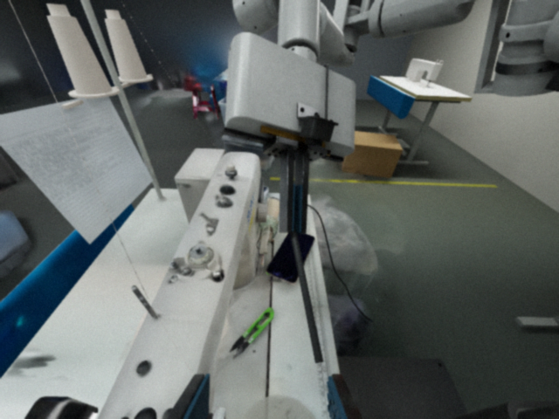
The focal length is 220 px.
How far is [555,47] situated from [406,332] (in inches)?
50.38

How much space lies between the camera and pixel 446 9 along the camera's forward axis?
0.330 metres

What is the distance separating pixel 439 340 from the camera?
1.133 metres

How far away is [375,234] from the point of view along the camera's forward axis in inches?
67.18

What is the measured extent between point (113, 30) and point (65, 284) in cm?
61.5

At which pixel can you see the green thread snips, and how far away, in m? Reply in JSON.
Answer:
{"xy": [267, 311], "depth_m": 0.439}

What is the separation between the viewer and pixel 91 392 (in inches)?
13.30

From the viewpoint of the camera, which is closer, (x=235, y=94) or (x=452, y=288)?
(x=235, y=94)

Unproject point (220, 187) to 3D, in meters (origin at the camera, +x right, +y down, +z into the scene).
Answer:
(-0.107, -0.041, 0.397)

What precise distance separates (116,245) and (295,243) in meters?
0.544

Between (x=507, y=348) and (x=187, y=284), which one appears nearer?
(x=187, y=284)

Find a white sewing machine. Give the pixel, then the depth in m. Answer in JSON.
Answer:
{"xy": [181, 346], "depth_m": 0.199}

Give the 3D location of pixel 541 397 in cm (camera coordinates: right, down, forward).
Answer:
(115.9, 83.4, 96.7)

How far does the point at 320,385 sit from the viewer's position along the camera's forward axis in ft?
1.168

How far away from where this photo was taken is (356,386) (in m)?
0.740

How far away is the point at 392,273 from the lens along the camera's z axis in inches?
56.45

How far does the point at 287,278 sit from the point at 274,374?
7.00 inches

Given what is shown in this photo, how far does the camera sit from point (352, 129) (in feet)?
0.873

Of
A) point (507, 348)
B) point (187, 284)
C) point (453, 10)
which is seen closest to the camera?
point (187, 284)
